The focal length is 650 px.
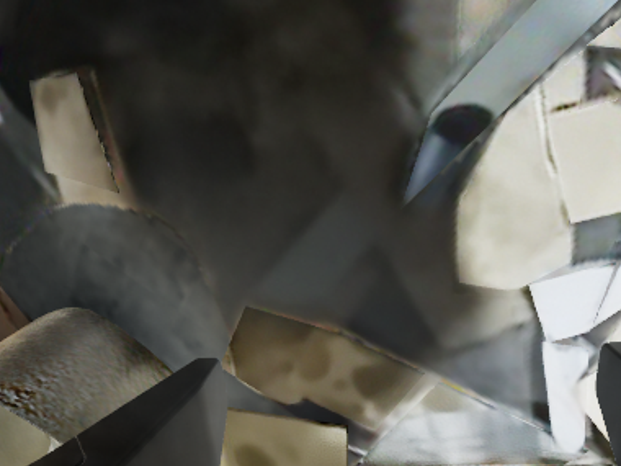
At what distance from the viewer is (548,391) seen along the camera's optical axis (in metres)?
0.23

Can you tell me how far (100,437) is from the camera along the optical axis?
0.253 ft

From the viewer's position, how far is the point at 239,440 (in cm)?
28.8

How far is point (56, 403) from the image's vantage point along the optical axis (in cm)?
22.5

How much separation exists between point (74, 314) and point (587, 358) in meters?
0.21

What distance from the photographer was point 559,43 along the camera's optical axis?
0.634ft

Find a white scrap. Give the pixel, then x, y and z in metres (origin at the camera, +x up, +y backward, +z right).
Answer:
(562,314), at (-0.028, -0.218, 0.090)

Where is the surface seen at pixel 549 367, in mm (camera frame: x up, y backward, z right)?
(-49, -227, 90)

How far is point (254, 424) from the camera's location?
282 mm

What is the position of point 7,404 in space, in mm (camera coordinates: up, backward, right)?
(-59, -212, -111)

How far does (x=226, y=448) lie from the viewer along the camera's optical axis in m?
0.29

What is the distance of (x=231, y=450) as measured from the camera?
0.29 meters
